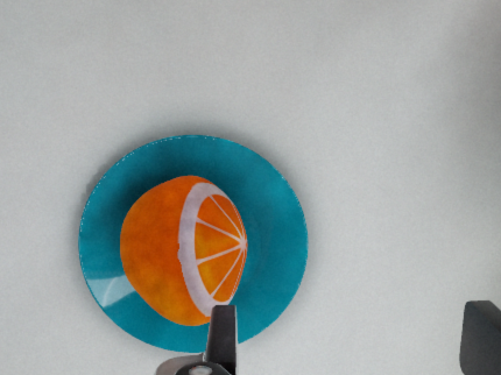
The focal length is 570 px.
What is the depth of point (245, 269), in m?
0.258
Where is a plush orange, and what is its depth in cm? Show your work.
Pixel: (190, 236)
Edge pixels: (137, 199), (233, 295)
Apparent size = √((233 − 137)² + (295 − 199)²) = 136 px
Physical size ≈ 5.2 cm
Distance = focal length × physical size ÷ apparent size = 570 × 5.2 ÷ 136 = 21.8 cm
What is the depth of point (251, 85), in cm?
23.4
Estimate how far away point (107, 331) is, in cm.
26.9
